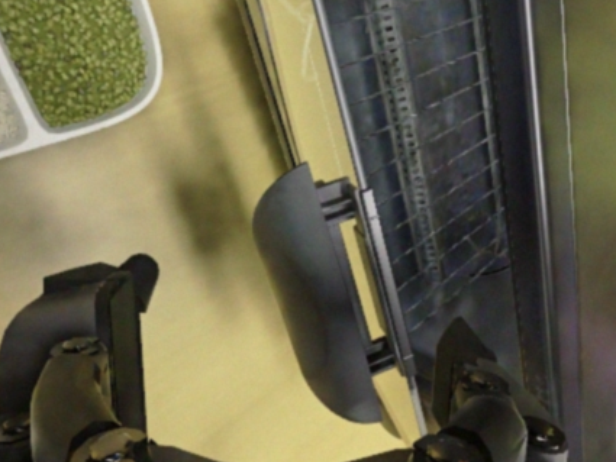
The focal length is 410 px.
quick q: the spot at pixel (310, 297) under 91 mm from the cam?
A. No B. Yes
A. No
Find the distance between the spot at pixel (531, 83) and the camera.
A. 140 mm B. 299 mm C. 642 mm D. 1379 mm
A. 140 mm
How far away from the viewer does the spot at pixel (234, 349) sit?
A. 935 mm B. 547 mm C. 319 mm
C. 319 mm
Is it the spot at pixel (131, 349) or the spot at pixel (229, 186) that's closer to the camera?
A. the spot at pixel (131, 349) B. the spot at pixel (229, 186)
A. the spot at pixel (131, 349)
